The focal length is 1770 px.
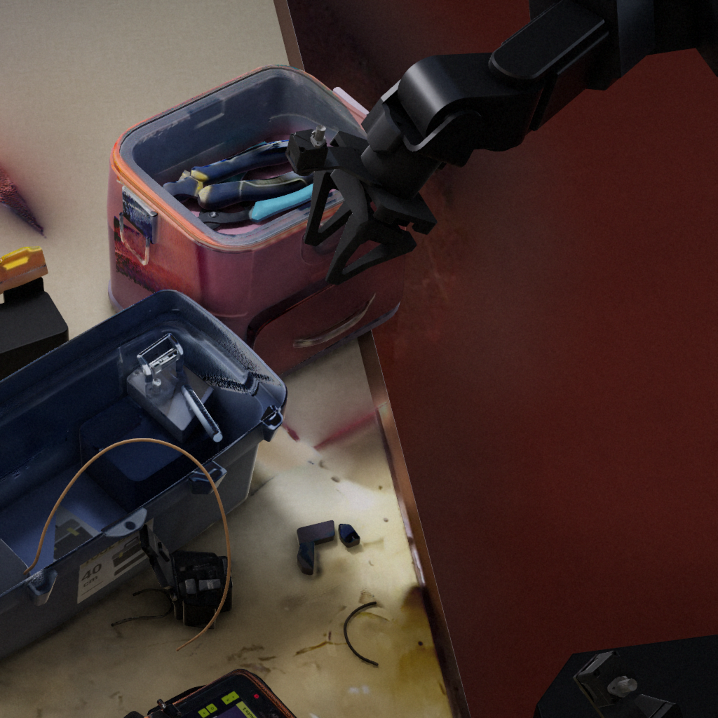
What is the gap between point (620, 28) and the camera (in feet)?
5.069

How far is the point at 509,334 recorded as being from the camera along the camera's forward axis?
2.809m

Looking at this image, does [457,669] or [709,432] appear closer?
[457,669]

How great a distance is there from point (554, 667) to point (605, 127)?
1155mm

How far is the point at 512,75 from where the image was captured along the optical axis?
4.710 feet

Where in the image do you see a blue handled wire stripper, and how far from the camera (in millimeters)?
(264, 208), 1691 millimeters

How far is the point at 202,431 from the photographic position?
5.224 feet

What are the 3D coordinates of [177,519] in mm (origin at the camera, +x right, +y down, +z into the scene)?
(-157, 139, 1531)

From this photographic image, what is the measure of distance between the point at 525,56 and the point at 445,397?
128.8 centimetres

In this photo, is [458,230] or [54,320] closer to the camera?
[54,320]

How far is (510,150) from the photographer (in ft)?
10.208

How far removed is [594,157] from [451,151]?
5.632ft

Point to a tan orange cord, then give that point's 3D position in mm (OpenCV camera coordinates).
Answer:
(48, 522), at (-251, 132, 1429)

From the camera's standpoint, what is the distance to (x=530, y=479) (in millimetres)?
2611

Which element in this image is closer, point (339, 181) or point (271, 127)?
point (339, 181)

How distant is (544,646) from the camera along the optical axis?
241.4cm

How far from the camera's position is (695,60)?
3.321 metres

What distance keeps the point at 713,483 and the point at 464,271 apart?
0.554 meters

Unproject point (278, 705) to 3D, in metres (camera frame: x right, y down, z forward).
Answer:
(-0.063, 0.273, 1.393)

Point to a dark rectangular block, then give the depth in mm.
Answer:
(316, 534), 1586 mm
